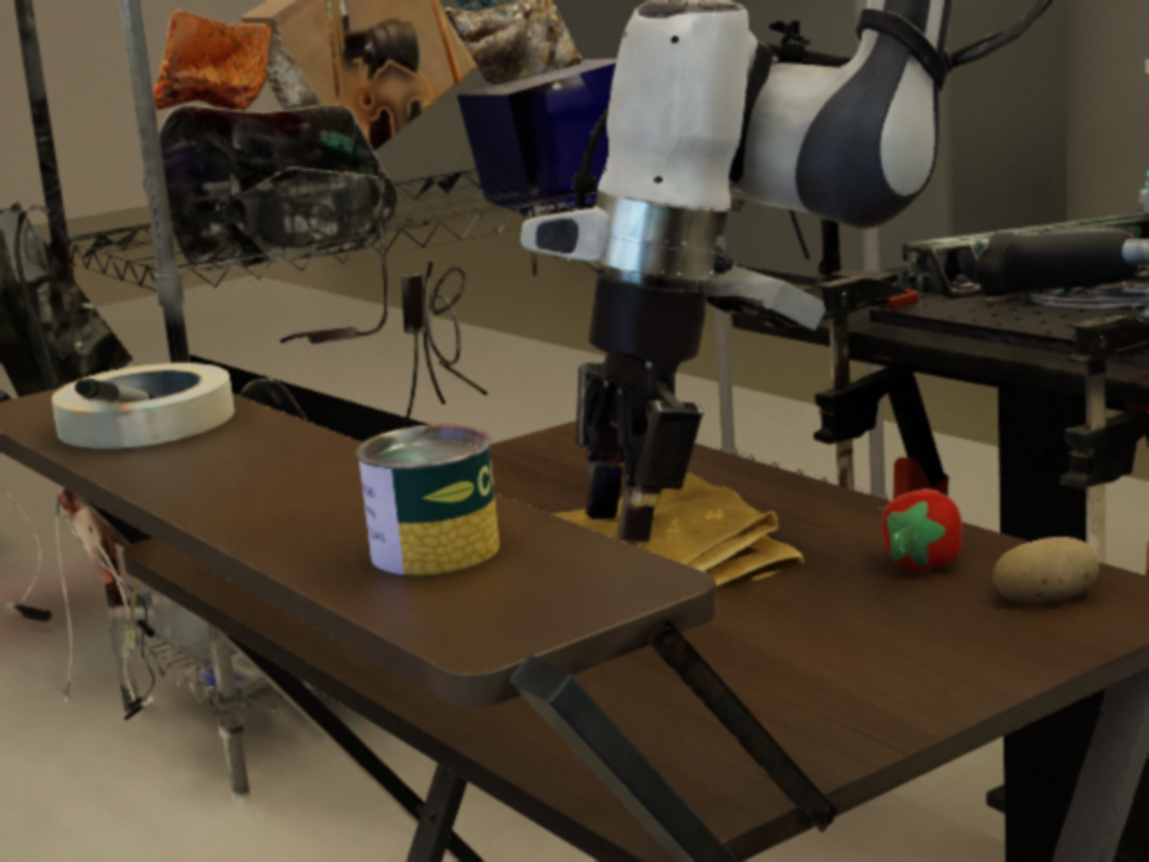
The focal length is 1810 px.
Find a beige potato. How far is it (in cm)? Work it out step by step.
Position in the image: (1054, 564)
Edges: (994, 578), (1098, 561)
Span in the image = sqrt((1098 - 994)^2 + (578 - 561)^2) = 105 px
True span ≈ 6.4 cm
Depth = focal length * true span / span in the image = 1810 * 6.4 / 105 = 110.3 cm
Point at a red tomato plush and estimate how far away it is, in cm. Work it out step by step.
Position in the image: (914, 530)
Edges: (883, 536), (962, 523)
Span in the image = sqrt((962 - 883)^2 + (536 - 523)^2) = 80 px
True span ≈ 5.1 cm
Depth = focal length * true span / span in the image = 1810 * 5.1 / 80 = 115.4 cm
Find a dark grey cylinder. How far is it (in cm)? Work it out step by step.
Position in the image: (1031, 252)
Edges: (1060, 228), (1063, 288)
Span in the image = sqrt((1063 - 1060)^2 + (288 - 228)^2) = 60 px
True span ≈ 5.2 cm
Depth = focal length * true span / span in the image = 1810 * 5.2 / 60 = 156.9 cm
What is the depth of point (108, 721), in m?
2.760
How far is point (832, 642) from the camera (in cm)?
107.3
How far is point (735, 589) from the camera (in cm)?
116.3
